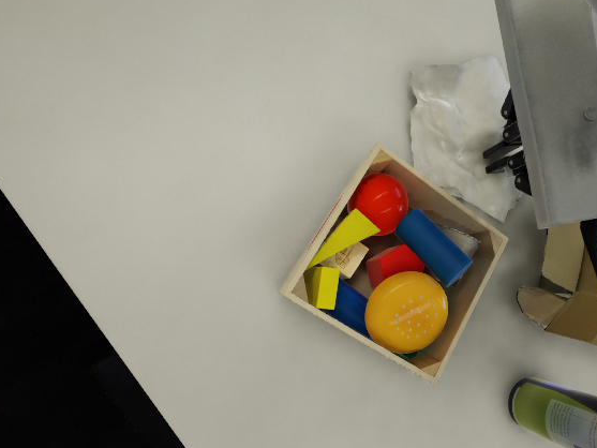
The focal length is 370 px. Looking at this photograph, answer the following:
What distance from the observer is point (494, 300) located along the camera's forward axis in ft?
1.059

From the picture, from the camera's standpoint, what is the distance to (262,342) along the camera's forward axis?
303mm

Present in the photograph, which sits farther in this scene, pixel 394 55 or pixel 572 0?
pixel 394 55

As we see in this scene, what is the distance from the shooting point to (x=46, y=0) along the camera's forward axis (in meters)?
0.336

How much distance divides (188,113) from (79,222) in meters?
0.113

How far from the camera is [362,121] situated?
34.2cm

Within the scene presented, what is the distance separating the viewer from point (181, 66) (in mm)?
336

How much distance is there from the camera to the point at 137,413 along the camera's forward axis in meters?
0.903

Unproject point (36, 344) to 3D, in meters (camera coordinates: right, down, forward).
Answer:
(-0.573, 0.293, 0.994)

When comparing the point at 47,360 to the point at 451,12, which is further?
the point at 47,360

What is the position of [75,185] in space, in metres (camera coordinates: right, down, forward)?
(-0.150, -0.023, 0.315)

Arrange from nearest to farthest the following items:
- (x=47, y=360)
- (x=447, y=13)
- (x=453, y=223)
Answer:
(x=453, y=223), (x=447, y=13), (x=47, y=360)

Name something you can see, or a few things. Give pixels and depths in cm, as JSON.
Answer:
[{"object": "blue cylinder", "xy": [423, 241], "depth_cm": 26.8}, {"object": "toy bun", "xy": [414, 302], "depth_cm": 25.4}]

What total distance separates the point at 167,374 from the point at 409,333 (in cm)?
18.4

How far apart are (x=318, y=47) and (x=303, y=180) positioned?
121 mm

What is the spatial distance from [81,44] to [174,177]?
0.113 m

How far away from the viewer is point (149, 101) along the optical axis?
329 mm

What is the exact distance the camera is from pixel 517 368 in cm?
31.3
